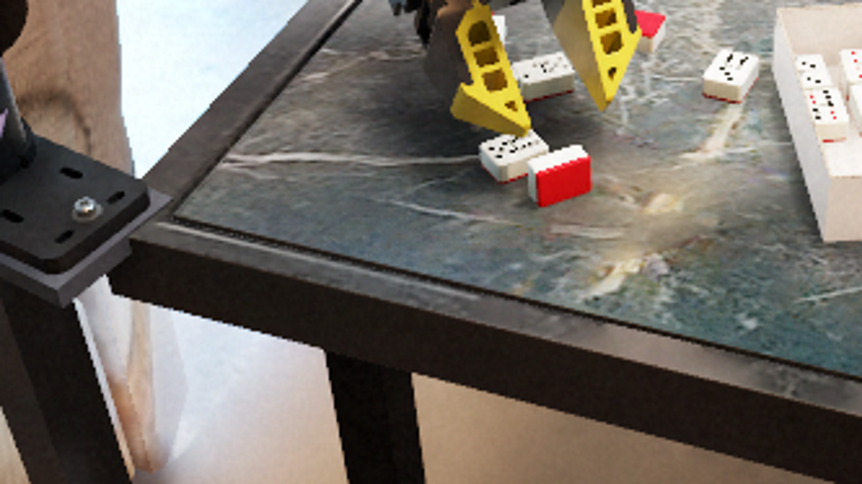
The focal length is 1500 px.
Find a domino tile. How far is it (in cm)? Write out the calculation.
Pixel: (570, 182)
Edges: (528, 185), (589, 166)
Size in the image = √((589 − 528)² + (185 − 166)²) = 64 px
Physical size ≈ 3.1 cm
Depth = focal length × physical size ÷ size in the image = 1500 × 3.1 ÷ 64 = 72.7 cm
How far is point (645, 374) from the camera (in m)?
0.651
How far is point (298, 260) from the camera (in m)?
0.716
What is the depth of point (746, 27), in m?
0.846
